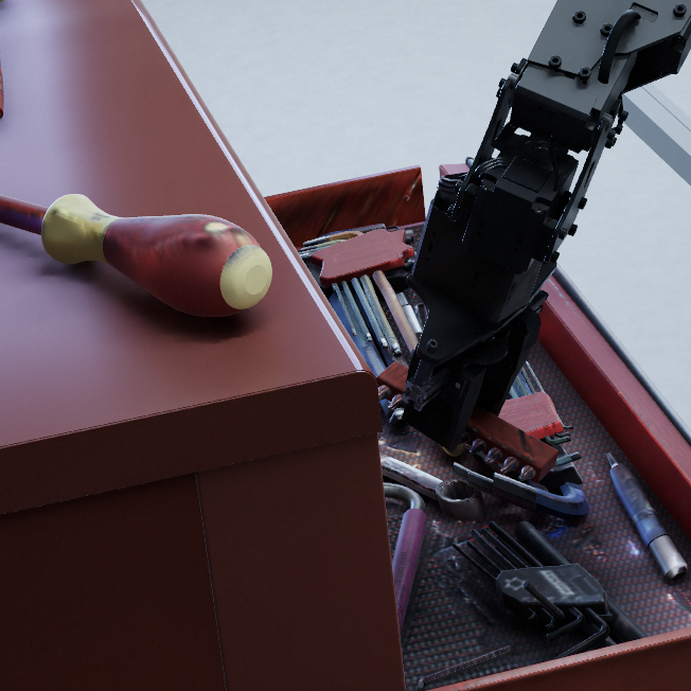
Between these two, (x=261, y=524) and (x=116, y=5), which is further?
(x=116, y=5)

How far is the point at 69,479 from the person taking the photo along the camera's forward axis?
3.671 feet

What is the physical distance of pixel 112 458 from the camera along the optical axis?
1120 millimetres

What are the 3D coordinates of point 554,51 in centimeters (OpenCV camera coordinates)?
(8.2, -11.5, 120.5)

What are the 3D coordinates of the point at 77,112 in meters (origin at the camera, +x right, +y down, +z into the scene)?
(-0.120, -0.104, 1.380)

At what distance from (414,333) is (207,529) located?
436 millimetres

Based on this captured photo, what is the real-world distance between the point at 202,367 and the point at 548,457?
215mm

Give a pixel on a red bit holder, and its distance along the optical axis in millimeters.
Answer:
(492,427), 1315 millimeters

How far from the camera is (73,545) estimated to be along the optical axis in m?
1.136

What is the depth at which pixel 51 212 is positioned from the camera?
4.015ft

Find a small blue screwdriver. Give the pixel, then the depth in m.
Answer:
(639, 508), 1.409 m

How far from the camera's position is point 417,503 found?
4.683 feet

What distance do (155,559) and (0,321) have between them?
12.0 centimetres

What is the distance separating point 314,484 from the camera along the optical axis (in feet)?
3.772

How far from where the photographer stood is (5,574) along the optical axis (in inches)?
44.64

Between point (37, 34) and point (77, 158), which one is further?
point (37, 34)

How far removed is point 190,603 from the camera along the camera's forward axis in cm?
116.0

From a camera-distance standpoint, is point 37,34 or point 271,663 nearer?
point 271,663

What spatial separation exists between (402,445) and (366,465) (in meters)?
0.346
